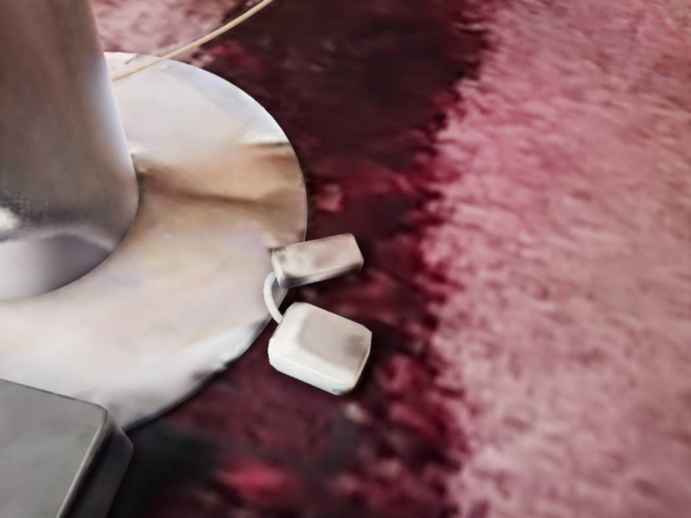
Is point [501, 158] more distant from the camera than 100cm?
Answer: No
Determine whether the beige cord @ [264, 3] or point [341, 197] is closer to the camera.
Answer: point [341, 197]
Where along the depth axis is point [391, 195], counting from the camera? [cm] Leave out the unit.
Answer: 52.3
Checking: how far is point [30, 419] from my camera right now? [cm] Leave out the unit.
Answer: 32.8
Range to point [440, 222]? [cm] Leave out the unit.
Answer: 50.8
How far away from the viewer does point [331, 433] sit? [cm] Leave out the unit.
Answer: 40.8
